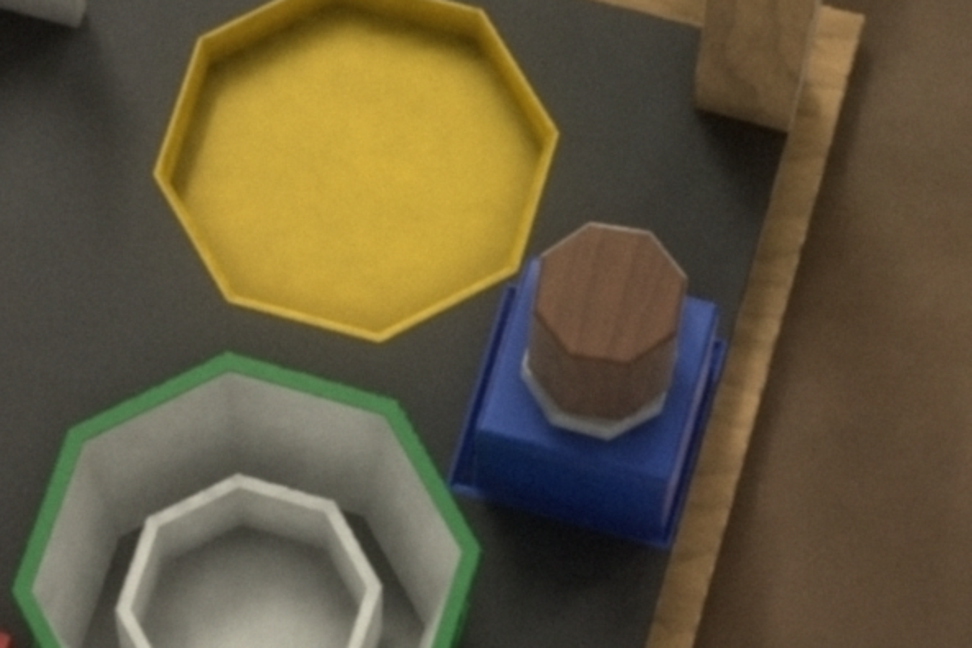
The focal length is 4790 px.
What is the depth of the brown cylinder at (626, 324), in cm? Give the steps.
Actual size: about 2.0 cm
Endpoints: (531, 310), (678, 333)
Size in the image = sqrt((678 - 531)^2 + (333 - 310)^2) = 149 px
Depth = focal length * actual size / size in the image = 4790 * 2.0 / 149 = 64.3 cm
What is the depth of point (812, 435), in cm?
69.9
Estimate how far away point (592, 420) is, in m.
0.658
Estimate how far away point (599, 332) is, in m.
0.639
